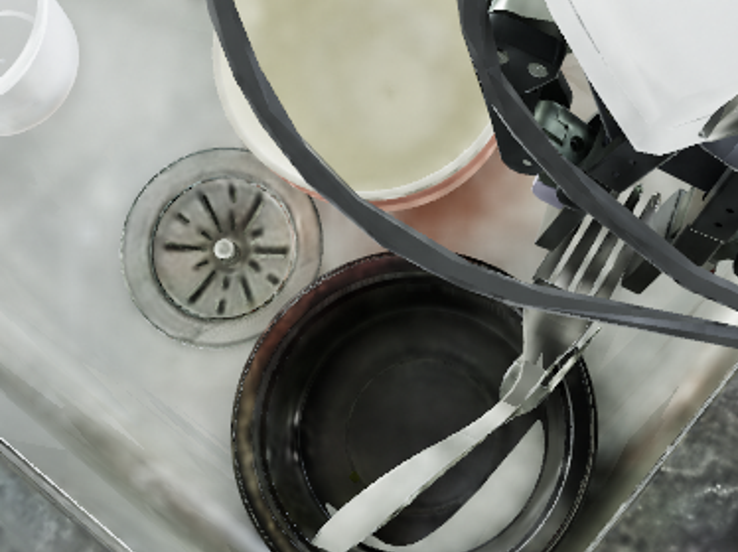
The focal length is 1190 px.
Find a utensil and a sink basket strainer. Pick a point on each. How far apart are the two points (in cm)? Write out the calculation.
Utensil: at (373, 509), depth ≈ 44.6 cm
Sink basket strainer: at (210, 235), depth ≈ 68.4 cm
Gap in the image plane ≈ 17.6 cm
Depth gap = 68.4 - 44.6 = 23.8 cm
Straight-line distance = sqrt(gap in the image plane^2 + depth gap^2) = sqrt(17.6^2 + 23.8^2) = 29.6 cm
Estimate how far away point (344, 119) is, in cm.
64.1
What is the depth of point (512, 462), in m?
0.633
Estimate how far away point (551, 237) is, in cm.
37.7
